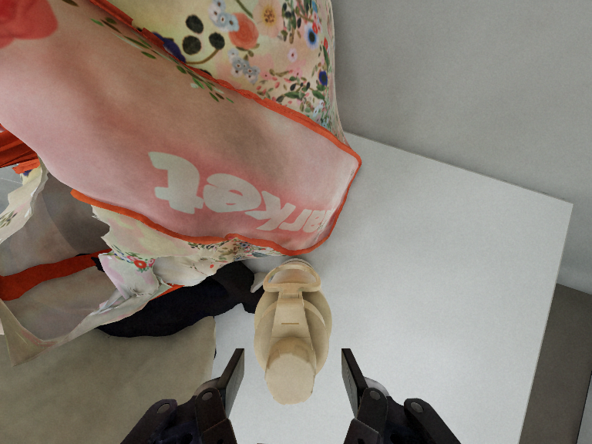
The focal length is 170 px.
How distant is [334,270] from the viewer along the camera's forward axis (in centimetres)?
39.0

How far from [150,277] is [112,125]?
0.151m

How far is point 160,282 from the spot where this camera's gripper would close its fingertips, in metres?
0.182

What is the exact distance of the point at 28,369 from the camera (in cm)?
19.6

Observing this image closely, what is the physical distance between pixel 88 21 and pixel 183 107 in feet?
0.161

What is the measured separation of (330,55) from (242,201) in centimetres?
17.5

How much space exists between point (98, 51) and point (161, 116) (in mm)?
34

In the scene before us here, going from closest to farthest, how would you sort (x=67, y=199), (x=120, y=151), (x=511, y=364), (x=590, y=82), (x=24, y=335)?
1. (x=120, y=151)
2. (x=24, y=335)
3. (x=590, y=82)
4. (x=67, y=199)
5. (x=511, y=364)

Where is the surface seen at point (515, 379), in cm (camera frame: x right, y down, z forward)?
(46.1, 33.1, 36.6)

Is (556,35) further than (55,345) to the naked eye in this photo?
Yes

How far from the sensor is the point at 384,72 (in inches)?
10.61

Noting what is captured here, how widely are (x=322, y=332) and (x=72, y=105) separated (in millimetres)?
222

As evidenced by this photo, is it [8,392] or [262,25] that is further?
[8,392]

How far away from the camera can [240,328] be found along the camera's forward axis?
1.262ft

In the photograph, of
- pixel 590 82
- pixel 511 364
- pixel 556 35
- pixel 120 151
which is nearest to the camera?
pixel 120 151

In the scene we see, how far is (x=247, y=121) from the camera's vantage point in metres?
0.141

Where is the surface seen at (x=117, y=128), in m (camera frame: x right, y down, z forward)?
(-0.102, -0.053, 0.099)

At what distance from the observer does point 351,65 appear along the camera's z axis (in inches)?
10.82

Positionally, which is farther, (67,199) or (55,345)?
(67,199)

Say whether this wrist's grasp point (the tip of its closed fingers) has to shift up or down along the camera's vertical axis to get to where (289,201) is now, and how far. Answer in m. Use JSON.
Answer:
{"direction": "up", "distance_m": 0.133}

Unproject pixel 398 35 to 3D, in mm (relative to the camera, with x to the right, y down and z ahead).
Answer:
(131, -236, 221)

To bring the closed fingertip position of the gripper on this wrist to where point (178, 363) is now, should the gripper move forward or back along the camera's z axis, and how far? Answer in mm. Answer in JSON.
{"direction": "forward", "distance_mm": 90}

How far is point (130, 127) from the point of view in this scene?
10.2 centimetres

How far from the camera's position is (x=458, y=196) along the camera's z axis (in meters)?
0.397

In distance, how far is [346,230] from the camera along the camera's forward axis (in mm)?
396

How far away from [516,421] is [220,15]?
0.780 metres

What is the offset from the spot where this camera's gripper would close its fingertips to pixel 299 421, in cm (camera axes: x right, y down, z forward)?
(1.0, 31.1, 22.2)
